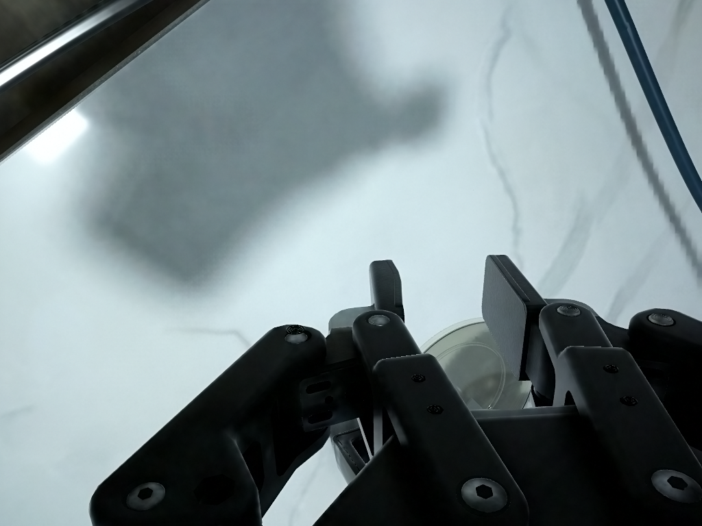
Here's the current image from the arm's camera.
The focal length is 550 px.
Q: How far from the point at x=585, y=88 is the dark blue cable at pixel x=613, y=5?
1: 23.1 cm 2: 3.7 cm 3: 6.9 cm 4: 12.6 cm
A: 3
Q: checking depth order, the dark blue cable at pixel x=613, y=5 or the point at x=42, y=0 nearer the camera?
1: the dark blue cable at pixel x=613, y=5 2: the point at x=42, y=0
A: 1
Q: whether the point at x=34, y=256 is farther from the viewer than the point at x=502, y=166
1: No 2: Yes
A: 1
